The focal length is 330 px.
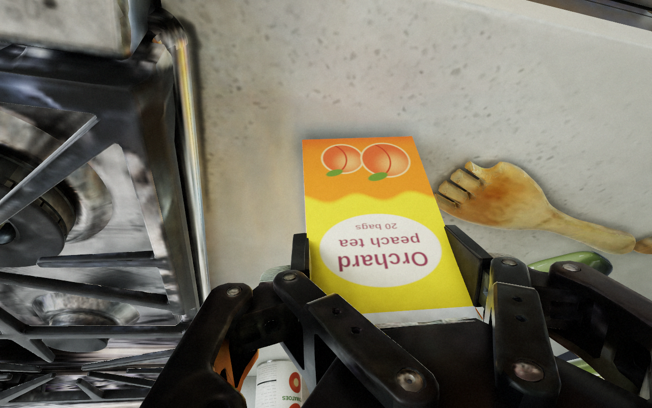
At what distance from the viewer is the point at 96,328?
0.982 ft

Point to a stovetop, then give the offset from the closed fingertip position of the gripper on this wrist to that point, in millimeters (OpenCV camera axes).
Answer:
[112, 88], offset (-105, -63, -43)

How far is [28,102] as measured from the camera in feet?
0.419

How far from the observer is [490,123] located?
210 mm

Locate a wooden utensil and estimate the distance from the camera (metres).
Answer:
[510, 187], 0.243 metres

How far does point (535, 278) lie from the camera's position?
119mm

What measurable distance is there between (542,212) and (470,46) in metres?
0.168

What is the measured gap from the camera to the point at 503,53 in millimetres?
176

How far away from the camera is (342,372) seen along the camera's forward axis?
0.080 metres

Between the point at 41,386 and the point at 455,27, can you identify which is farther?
the point at 41,386

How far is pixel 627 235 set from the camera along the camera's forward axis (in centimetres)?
31.4

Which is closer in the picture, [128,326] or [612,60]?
[612,60]

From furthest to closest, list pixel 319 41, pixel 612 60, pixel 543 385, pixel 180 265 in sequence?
pixel 180 265
pixel 612 60
pixel 319 41
pixel 543 385

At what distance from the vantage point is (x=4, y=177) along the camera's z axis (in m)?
0.209

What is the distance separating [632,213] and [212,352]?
377mm

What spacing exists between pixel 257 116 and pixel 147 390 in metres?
0.487

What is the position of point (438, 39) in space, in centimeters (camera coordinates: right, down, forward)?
(5.7, -8.3, 16.7)

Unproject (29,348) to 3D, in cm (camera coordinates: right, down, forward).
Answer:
(-27.6, 13.5, 30.9)

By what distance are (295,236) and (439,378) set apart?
0.301 ft
